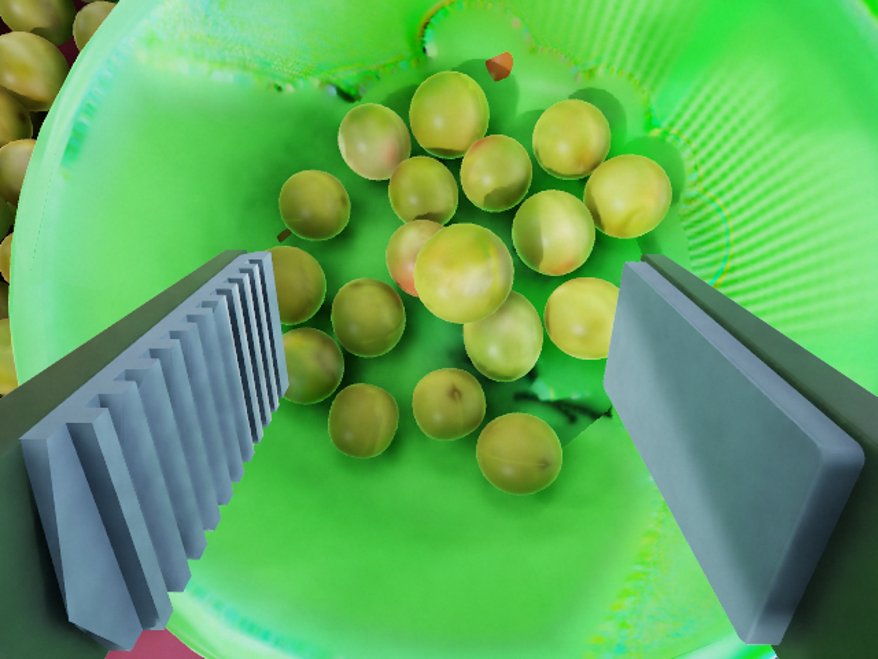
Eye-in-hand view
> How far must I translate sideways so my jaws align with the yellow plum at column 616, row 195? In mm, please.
It comes to 70 millimetres right.
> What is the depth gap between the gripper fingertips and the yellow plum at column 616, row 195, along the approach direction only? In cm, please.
13.2 centimetres in the pointing direction.
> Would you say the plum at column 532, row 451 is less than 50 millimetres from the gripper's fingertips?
No.
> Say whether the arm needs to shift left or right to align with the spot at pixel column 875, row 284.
right
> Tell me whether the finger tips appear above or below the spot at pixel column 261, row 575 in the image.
In the image, the finger tips are above the spot at pixel column 261, row 575.
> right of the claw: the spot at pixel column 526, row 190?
Yes.
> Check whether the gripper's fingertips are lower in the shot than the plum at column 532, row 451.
No.
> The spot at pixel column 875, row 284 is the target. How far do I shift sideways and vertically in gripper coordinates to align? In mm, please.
Shift 125 millimetres right and 16 millimetres down.
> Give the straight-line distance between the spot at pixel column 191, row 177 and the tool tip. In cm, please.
Roughly 17.0 centimetres.
